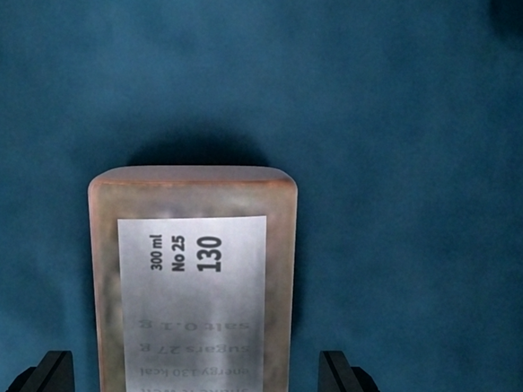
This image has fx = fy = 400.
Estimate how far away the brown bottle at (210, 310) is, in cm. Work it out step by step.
Physical size ≈ 5.9 cm
Endpoints: (95, 310), (291, 310)
Size in the image = 291 - 95 = 196 px
Distance from the camera = focal length × physical size / size in the image = 400 × 5.9 / 196 = 12.0 cm
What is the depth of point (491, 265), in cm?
15.5
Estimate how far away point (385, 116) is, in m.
0.145
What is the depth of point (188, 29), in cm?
13.9
